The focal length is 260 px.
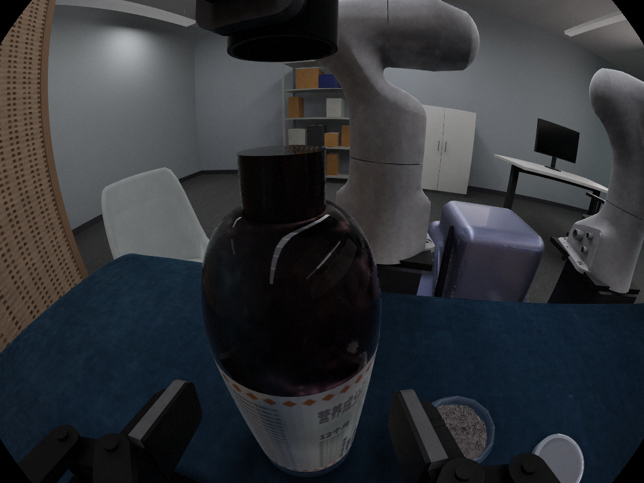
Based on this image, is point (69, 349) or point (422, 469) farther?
point (69, 349)

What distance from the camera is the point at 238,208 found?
7.5 cm

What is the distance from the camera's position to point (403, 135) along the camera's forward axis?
0.297 meters

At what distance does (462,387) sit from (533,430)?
8.4cm

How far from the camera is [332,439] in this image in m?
0.090

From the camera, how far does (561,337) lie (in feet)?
0.676

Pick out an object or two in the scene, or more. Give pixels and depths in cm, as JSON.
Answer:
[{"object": "dark brown bottle", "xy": [296, 383], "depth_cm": 6.3}]

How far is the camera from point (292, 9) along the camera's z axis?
0.034 meters

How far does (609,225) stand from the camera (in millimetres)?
260

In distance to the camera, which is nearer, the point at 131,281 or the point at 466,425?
the point at 466,425

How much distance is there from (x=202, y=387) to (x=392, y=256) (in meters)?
0.288

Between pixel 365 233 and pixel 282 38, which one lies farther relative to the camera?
pixel 365 233

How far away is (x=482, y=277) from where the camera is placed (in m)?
0.438

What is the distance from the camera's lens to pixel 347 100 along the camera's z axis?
0.323 meters

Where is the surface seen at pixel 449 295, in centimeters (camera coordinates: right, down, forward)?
(26.0, 11.0, 48.1)

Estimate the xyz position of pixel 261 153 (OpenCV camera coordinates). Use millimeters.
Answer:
(-14, -21, 59)

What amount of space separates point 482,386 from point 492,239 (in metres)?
0.314

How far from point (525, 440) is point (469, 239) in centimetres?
35.8
